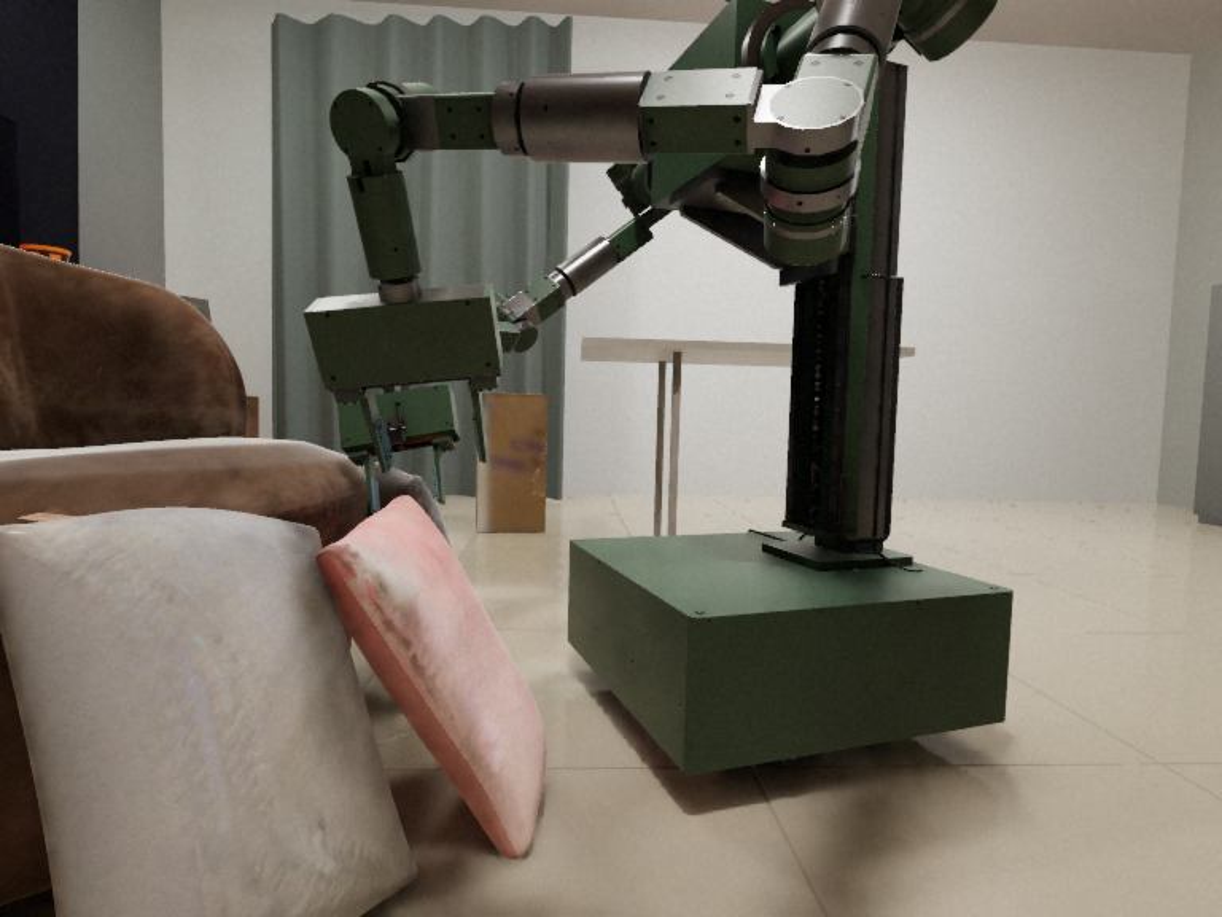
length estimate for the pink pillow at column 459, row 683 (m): 0.37
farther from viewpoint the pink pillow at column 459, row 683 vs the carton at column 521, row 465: carton
